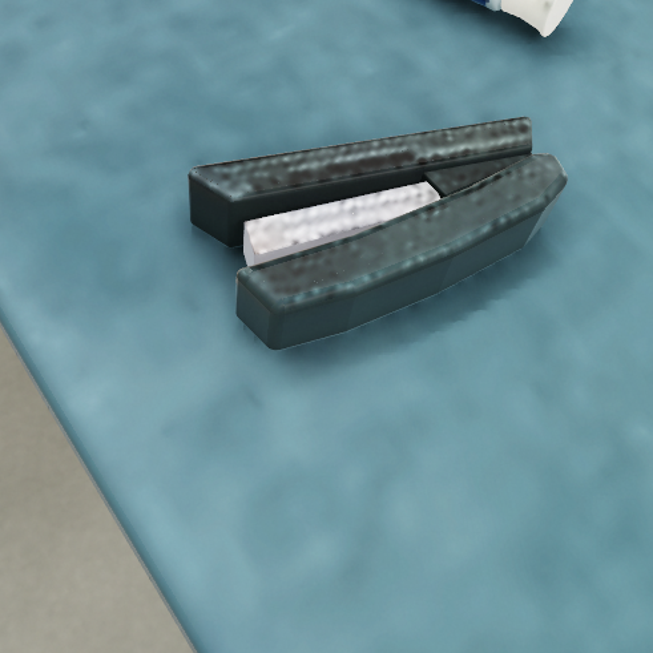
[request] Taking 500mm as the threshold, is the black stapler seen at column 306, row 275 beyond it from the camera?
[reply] No.
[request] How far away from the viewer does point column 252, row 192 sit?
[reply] 252mm.
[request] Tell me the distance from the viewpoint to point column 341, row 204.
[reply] 260mm.
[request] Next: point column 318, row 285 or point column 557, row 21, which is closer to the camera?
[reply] Point column 318, row 285.
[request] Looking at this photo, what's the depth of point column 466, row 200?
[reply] 258mm.
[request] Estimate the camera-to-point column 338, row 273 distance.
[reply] 241mm.
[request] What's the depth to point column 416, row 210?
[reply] 255mm.
